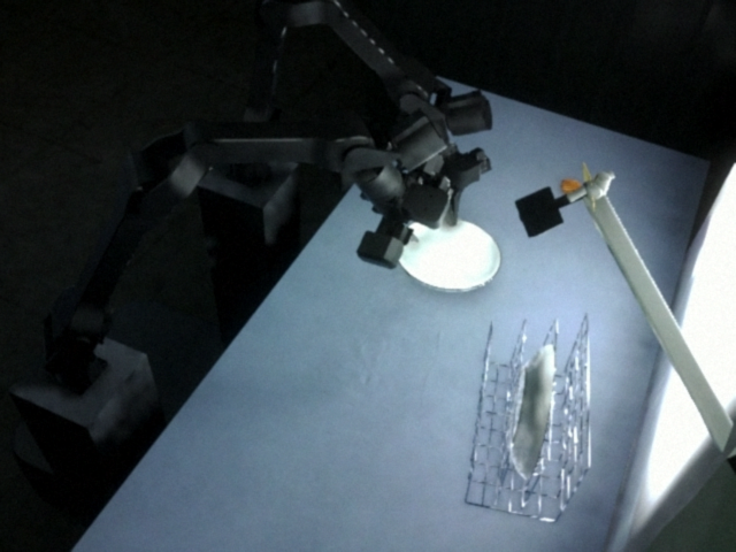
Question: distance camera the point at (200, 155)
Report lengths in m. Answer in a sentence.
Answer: I'd estimate 0.868 m.

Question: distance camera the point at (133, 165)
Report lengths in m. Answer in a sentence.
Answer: I'd estimate 0.886 m.

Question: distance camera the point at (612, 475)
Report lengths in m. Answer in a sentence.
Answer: I'd estimate 1.039 m.

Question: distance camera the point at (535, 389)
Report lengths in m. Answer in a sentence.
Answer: I'd estimate 0.932 m.

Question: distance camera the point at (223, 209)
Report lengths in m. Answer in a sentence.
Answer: I'd estimate 1.411 m.

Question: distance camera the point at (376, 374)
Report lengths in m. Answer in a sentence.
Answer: I'd estimate 1.131 m.

